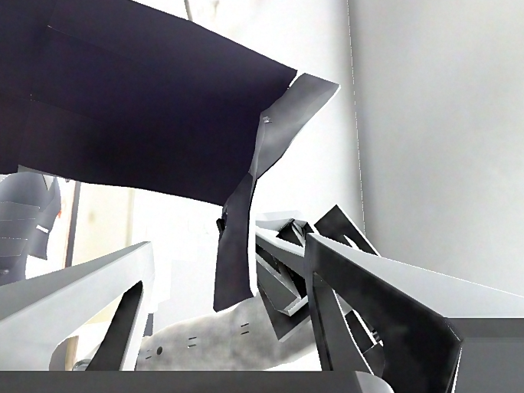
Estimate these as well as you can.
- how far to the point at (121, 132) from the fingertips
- 0.140 m
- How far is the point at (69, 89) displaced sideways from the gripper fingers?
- 0.095 m to the left
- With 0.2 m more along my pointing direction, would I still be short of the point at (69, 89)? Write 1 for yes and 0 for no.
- 0
